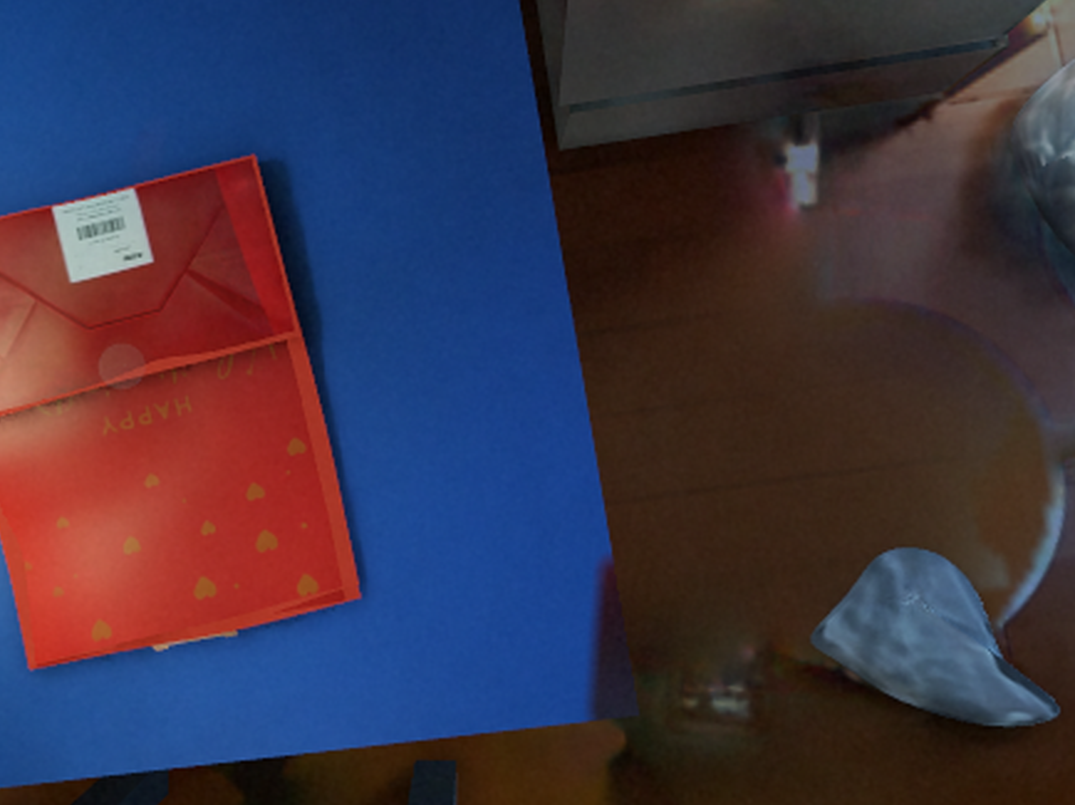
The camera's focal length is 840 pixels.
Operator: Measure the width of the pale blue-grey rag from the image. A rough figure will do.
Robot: about 5 inches
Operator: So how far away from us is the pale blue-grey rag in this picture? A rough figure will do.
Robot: about 33 inches
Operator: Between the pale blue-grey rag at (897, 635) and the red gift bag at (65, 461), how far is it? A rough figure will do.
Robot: about 31 inches
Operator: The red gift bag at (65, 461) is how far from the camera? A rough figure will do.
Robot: about 17 inches
